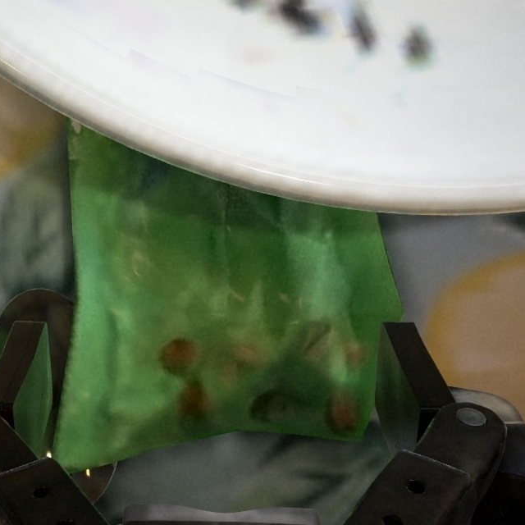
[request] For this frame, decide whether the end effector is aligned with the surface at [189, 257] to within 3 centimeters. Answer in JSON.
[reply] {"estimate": true}
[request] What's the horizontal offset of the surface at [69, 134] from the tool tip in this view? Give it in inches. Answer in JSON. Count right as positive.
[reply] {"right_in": -1.4}
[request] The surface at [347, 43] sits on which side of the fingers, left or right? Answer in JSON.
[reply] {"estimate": "right"}
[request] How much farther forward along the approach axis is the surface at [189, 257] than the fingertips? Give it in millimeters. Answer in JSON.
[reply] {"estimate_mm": 26}
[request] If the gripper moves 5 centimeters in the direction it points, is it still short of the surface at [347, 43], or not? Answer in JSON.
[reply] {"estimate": false}
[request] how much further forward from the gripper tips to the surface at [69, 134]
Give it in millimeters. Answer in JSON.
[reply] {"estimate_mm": 37}
